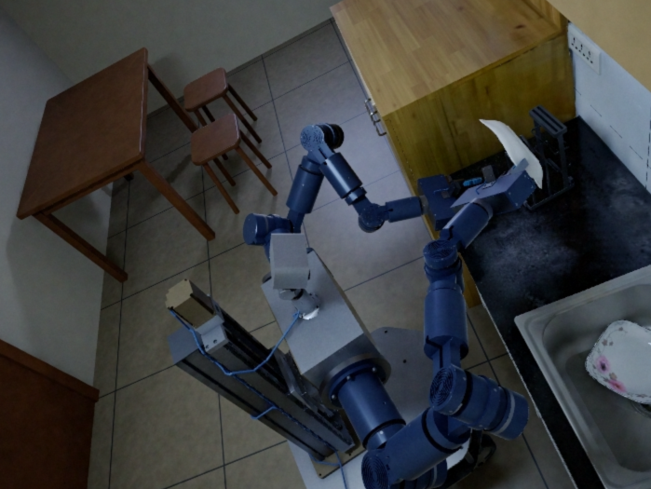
Depth reading at the white plate at (520, 149)? -> Roughly 1.13 metres from the viewpoint.
From this vantage point, how far off is the brown wooden cabinet at (386, 124)? -> Close to 1.47 metres.
camera to the metal dish rack at (549, 122) distance pls -> 1.32 metres or so.
What is the distance between the camera and the point at (374, 320)? -> Roughly 2.41 metres.
Compute the depth of the white power socket at (587, 52) in camera coordinates. -> 1.33 metres or so.
